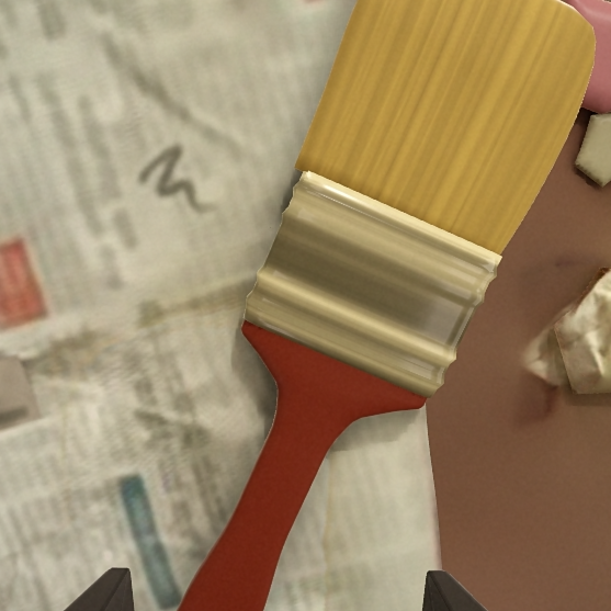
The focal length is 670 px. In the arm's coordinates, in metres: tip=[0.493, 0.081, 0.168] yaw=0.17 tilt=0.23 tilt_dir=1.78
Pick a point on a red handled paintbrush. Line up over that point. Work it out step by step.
Red handled paintbrush: pixel (472, 121)
Spot straight below the gripper: (283, 444)
Offset right in the image ≈ 0.043 m
Offset up in the image ≈ 0.081 m
Image right, in the arm's axes = (cos(yaw), sin(yaw)) = (cos(0.17), sin(0.17)) = (0.986, 0.169)
Image up, in the arm's axes = (-sin(yaw), cos(yaw)) = (-0.169, 0.986)
Move = offset right × image right + offset up × image up = 0.043 × (0.986, 0.169) + 0.081 × (-0.169, 0.986) = (0.029, 0.087) m
Target = tip + move = (0.493, 0.081) + (0.029, 0.087) = (0.522, 0.168) m
Length of the move = √(0.029² + 0.087²) = 0.092 m
Lined up already (within 0.02 m)? 0.092 ≥ 0.02, so no
